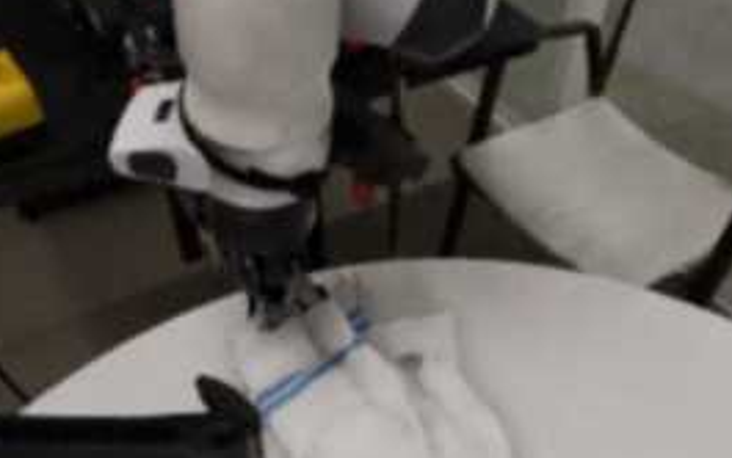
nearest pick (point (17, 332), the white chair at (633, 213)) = white chair at (633, 213)
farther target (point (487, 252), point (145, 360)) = point (487, 252)
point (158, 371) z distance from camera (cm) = 64.2
